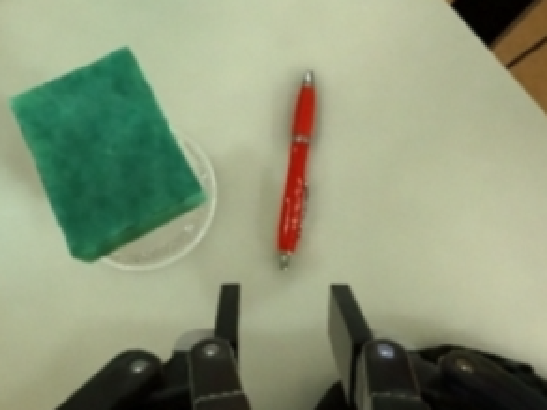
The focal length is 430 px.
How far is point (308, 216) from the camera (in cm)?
27.8
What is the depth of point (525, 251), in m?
0.273
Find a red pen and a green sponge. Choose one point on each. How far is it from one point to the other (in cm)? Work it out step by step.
Red pen: pixel (287, 208), depth ≈ 26.7 cm
Green sponge: pixel (148, 180), depth ≈ 18.1 cm
Offset across the image ≈ 7.0 cm
Depth offset = 26.7 − 18.1 = 8.6 cm
Total distance = √(offset across the image² + depth offset²) = √(7.0² + 8.6²) = 11.1 cm
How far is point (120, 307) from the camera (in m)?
0.261
